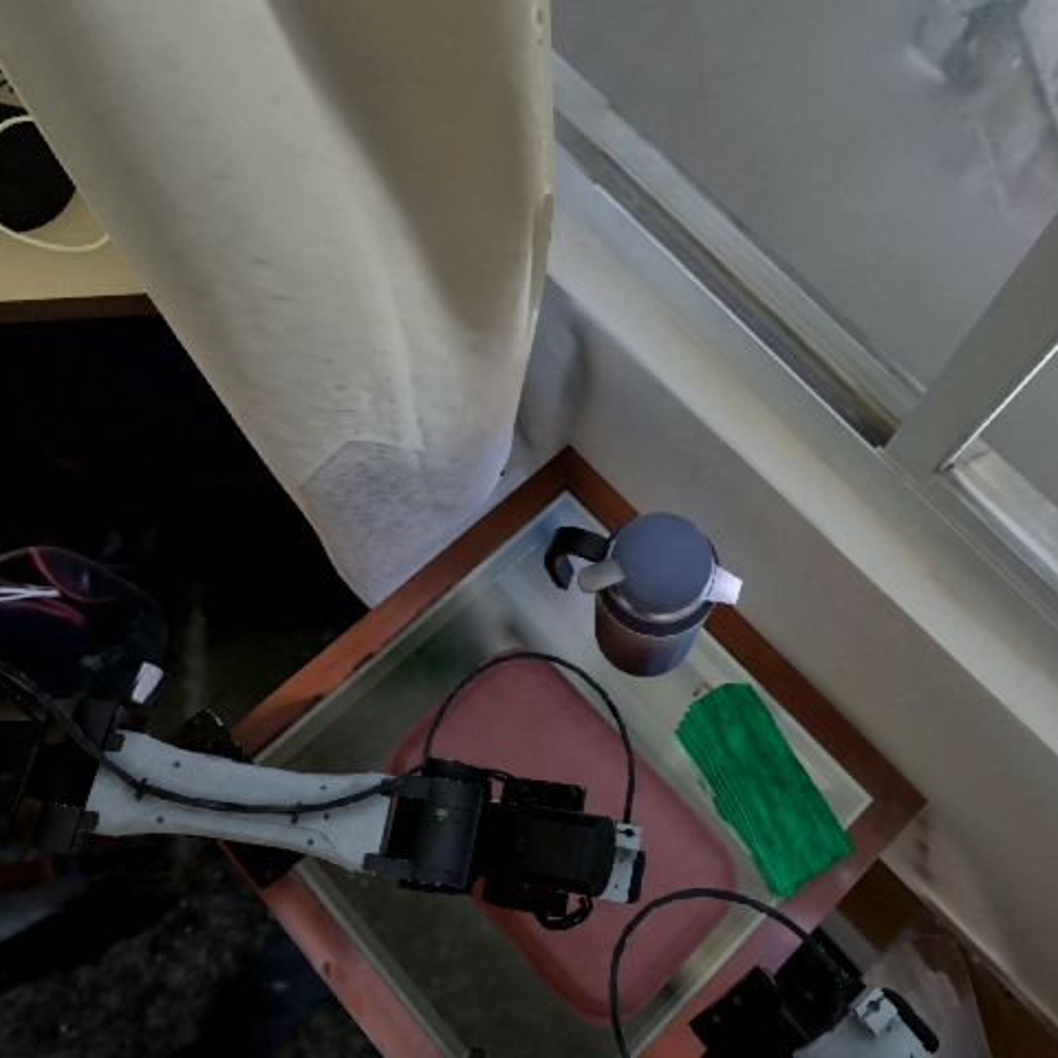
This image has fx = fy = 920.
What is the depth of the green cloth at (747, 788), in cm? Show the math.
Real size ≈ 10.7 cm
Edges: (716, 809), (796, 758)
Size in the image = √((796 − 716)² + (809 − 758)²) = 95 px
Depth = focal length × real size ÷ size in the image = 920 × 10.7 ÷ 95 = 103.6 cm
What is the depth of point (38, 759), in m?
0.619
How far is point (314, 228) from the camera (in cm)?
50.9
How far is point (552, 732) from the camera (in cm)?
100.6
